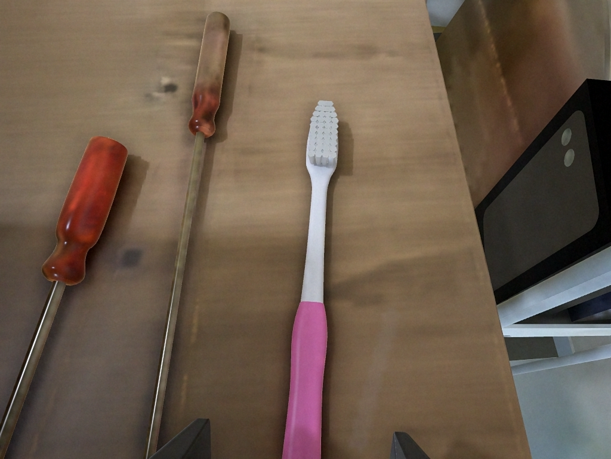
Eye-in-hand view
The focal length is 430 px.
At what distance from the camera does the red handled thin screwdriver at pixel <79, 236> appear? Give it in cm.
15.0
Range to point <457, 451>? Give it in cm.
13.7
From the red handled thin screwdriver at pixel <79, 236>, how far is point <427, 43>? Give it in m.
0.171
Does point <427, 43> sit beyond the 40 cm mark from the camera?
no
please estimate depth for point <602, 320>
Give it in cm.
36.0
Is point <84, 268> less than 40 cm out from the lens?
yes
